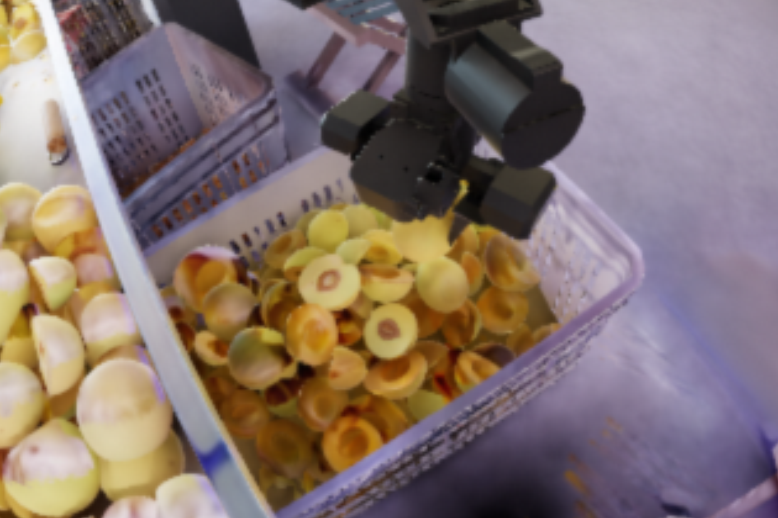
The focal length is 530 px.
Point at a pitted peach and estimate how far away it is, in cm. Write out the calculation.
Position in the image: (302, 331)
Opposite edges: (289, 313), (330, 355)
Span in the image = √((330 − 289)² + (355 − 313)²) = 59 px
Physical span ≈ 6.2 cm
Depth = focal length × physical span / span in the image = 530 × 6.2 / 59 = 55.7 cm
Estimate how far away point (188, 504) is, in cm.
26.9
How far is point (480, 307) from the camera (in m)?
0.633
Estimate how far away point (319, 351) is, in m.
0.541
